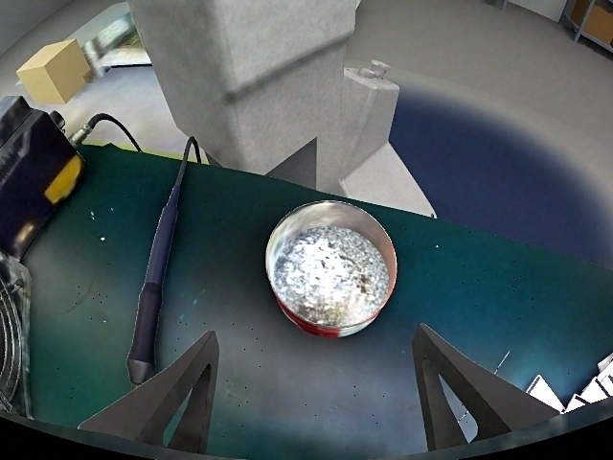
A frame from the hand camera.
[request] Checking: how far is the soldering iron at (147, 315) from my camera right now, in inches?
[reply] Its depth is about 7.9 inches.
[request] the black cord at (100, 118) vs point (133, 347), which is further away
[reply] The black cord at (100, 118).
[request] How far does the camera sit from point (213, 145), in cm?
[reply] Its depth is about 32.1 centimetres.
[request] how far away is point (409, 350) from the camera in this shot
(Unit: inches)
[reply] It's roughly 8.0 inches from the lens.
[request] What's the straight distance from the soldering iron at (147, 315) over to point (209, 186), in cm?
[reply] About 12.9 centimetres.
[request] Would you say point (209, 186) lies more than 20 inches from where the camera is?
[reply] no
